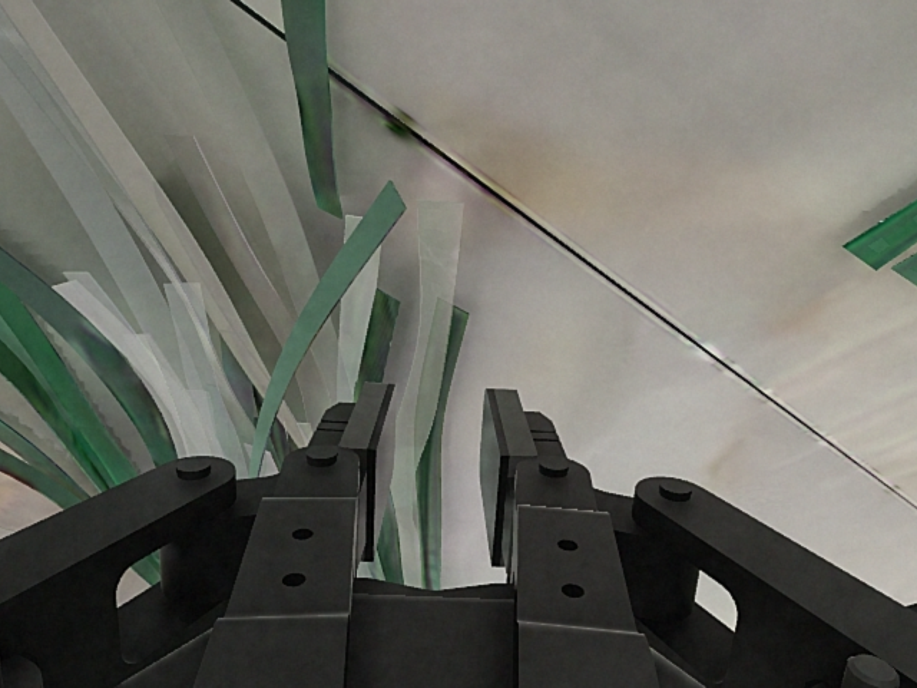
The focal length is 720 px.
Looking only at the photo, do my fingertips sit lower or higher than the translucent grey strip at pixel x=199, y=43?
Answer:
lower
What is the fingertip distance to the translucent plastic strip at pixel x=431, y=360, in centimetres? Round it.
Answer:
5 centimetres
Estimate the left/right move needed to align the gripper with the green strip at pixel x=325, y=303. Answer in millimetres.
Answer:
28 millimetres left
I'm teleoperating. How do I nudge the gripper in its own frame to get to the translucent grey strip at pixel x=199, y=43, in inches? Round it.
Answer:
2 inches left / 3 inches up / 1 inch forward
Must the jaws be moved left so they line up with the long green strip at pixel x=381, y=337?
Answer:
yes
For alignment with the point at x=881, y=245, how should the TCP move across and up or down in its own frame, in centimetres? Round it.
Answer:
11 centimetres right / 4 centimetres up
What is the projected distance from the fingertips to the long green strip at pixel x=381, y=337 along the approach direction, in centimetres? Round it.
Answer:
5 centimetres
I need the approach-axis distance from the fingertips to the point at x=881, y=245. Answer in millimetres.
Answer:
33 millimetres
